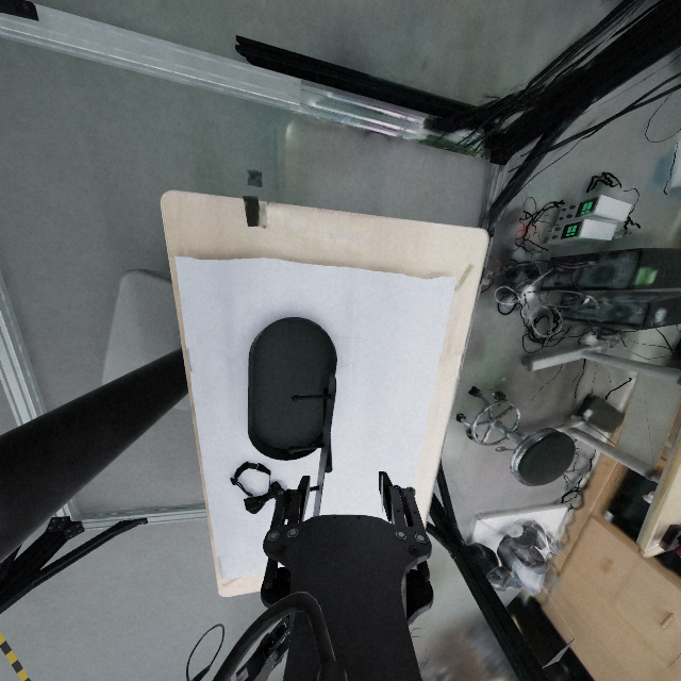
gripper translation to the black bow tie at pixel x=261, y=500 - 18.6 cm to the left, then 20.9 cm down, then 30.7 cm forward.
jaw alignment to the black stand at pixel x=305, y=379 - 7.4 cm to the left, then 7.4 cm up.
jaw alignment to point x=292, y=408 - 10.5 cm to the left, then 1.3 cm up.
